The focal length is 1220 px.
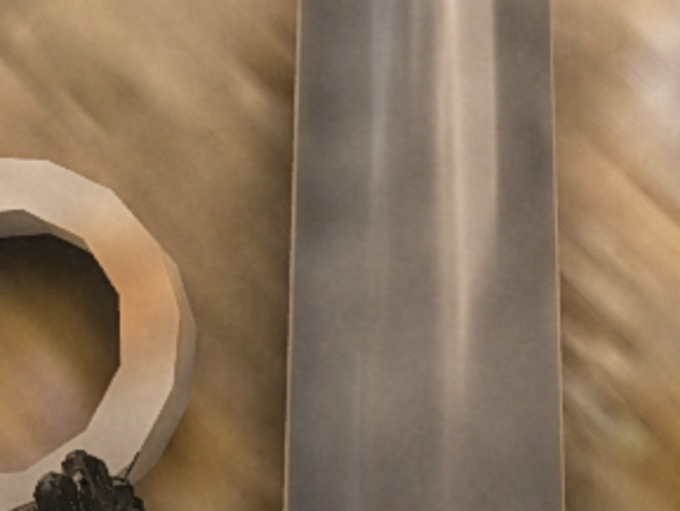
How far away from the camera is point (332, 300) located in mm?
99

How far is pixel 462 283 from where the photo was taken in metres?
0.097

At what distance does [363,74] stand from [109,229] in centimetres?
2.9

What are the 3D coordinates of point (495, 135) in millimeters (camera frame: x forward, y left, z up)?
(101, -13, 10)

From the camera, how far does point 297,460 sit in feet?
0.329

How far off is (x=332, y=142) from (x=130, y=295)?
2.5 cm

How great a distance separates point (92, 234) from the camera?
11.4 cm

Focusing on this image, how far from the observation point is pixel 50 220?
0.376 ft

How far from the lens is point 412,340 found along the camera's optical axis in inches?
3.76

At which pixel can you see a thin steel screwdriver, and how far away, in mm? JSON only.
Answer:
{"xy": [391, 288], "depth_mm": 97}

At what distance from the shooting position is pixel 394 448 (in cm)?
9.4

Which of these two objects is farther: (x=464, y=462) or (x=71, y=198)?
(x=71, y=198)

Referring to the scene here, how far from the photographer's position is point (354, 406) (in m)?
0.096

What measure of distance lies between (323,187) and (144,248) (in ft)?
0.067

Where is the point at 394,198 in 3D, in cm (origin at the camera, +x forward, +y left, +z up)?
(9.9, -0.4, 0.5)
